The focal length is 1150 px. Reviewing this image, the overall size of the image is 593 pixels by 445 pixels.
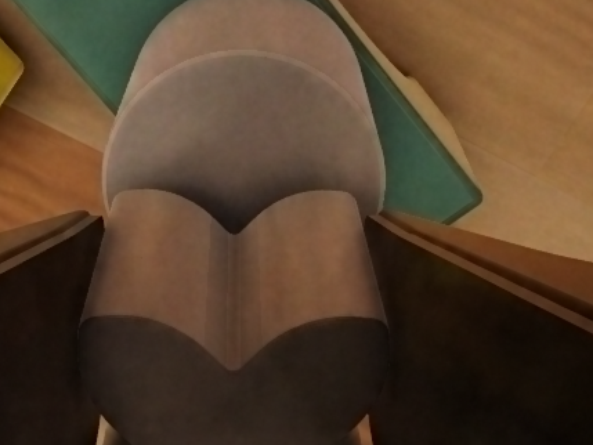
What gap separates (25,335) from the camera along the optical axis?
0.225ft

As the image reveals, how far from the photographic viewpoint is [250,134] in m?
0.11

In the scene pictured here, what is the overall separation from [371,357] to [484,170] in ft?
0.32

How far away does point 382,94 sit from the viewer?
0.468ft

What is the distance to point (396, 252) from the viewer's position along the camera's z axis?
8.5cm

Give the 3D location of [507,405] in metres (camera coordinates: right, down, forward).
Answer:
(0.010, 0.009, 0.057)

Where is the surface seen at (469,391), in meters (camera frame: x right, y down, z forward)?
(0.010, 0.009, 0.065)

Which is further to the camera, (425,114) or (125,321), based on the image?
(425,114)

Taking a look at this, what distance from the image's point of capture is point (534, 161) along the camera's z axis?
180 mm

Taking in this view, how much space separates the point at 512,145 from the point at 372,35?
0.03m

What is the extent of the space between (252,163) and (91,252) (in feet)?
0.08

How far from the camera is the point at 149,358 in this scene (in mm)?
87

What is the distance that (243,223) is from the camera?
0.382 feet

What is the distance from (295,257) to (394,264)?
1.4 cm

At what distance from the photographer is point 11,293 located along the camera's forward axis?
6.4 centimetres

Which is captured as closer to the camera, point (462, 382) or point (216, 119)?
point (462, 382)

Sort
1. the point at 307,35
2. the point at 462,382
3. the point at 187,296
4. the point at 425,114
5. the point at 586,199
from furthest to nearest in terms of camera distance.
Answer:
the point at 586,199
the point at 425,114
the point at 307,35
the point at 187,296
the point at 462,382
